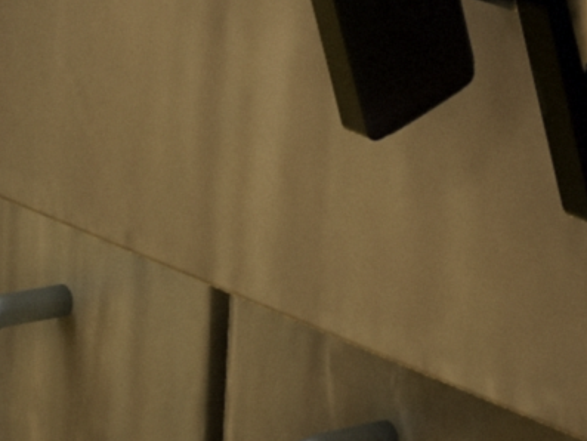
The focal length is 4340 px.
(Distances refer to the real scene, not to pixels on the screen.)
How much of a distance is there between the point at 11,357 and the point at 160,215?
18.8 centimetres

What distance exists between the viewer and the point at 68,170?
77.0 centimetres

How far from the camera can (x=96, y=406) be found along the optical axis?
908 mm

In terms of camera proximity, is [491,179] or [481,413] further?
[481,413]

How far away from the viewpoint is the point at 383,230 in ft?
2.30

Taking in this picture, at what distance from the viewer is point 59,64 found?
768 millimetres

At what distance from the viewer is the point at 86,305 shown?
2.975 ft

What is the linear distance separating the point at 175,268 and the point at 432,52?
0.13 meters

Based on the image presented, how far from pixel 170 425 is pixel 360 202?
0.19 meters

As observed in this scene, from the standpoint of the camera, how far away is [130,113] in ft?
2.47

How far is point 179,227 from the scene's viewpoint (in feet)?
2.45

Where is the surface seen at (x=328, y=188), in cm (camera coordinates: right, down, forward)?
(0.6, -0.5, 71.2)

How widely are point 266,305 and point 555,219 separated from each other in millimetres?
77

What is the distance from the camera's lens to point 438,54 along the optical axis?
2.078 feet

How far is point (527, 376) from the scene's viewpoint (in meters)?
0.68

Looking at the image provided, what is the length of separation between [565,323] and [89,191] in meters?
0.13

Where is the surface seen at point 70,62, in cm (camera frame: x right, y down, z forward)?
(-3.9, -2.8, 76.6)

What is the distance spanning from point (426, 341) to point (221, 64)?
6.6cm

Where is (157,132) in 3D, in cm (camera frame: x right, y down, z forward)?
(-2.3, -1.5, 74.8)

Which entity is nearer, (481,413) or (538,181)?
(538,181)
